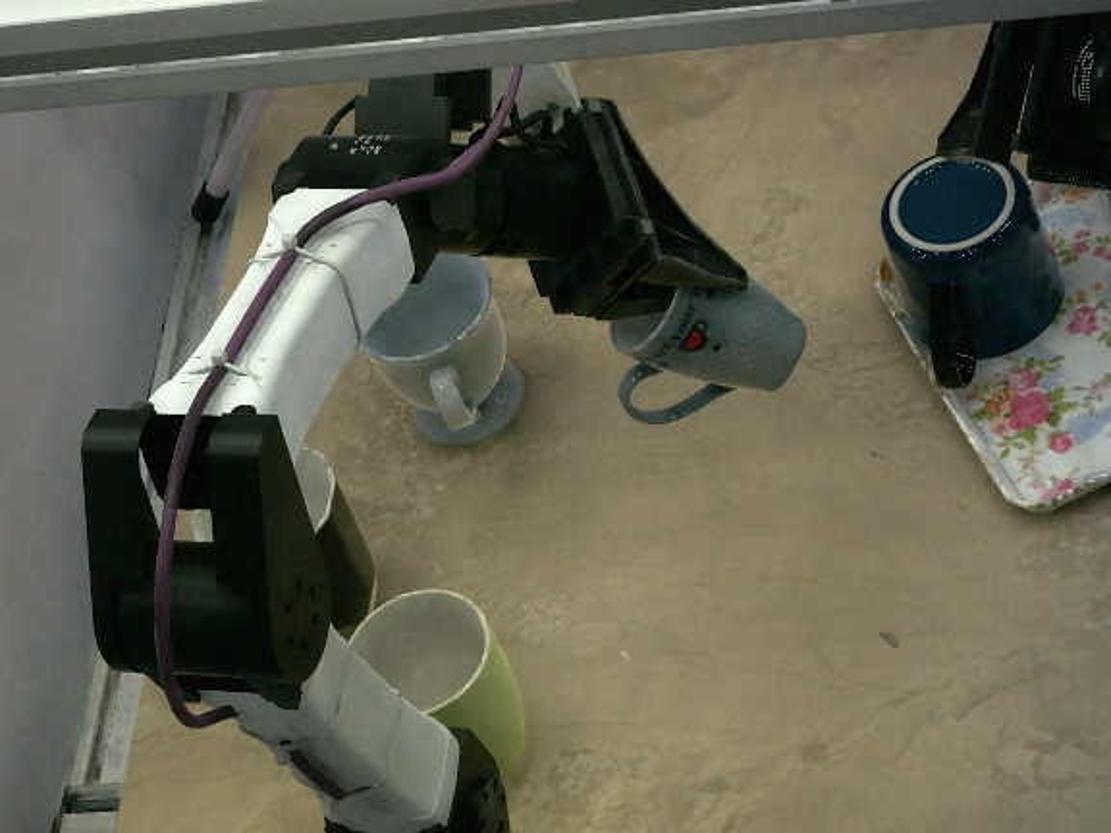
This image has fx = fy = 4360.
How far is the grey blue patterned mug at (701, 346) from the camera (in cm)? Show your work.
Physical size: about 9.2 cm
Opposite edges: (632, 367), (800, 318)
Apparent size = sqrt((800 - 632)^2 + (367 - 318)^2) = 175 px
Depth = focal length * physical size / apparent size = 4360 * 9.2 / 175 = 229.2 cm
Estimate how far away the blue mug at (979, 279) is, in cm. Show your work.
Physical size: about 11.7 cm
Opposite edges: (927, 158), (1011, 352)
Apparent size = sqrt((1011 - 927)^2 + (352 - 158)^2) = 211 px
Depth = focal length * physical size / apparent size = 4360 * 11.7 / 211 = 241.8 cm
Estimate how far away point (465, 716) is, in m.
2.280
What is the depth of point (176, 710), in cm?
193.3
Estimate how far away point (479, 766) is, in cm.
219.3
